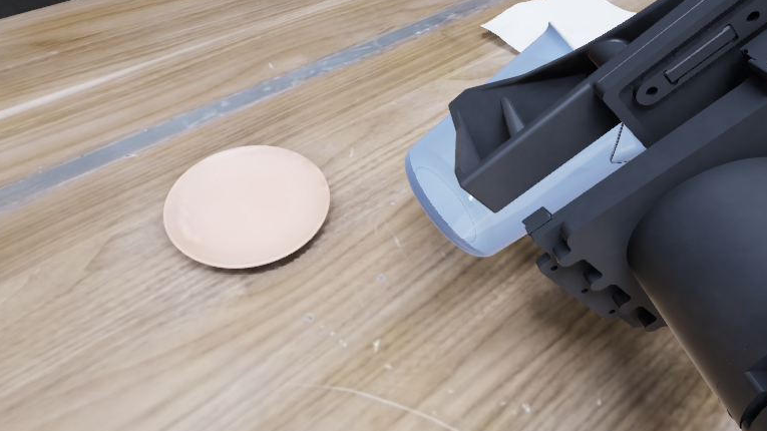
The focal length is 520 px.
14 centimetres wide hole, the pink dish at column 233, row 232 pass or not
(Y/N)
Y
